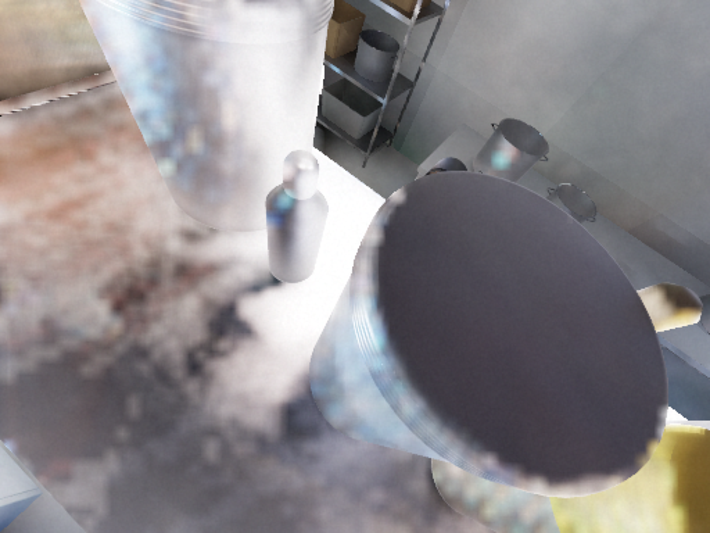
Question: What's the depth to the small bottle at x=289, y=232?
Answer: Around 6.4 inches

Question: Would point x=608, y=517 be farther from the viewpoint than point x=113, y=306? Reply YES or NO.
Answer: NO

Question: Between the round container at x=474, y=332 and point x=387, y=290, how far is it?
Answer: Around 0.9 inches

Question: At what distance from the camera does the round container at x=474, y=332 appear?
Answer: Around 2.6 inches

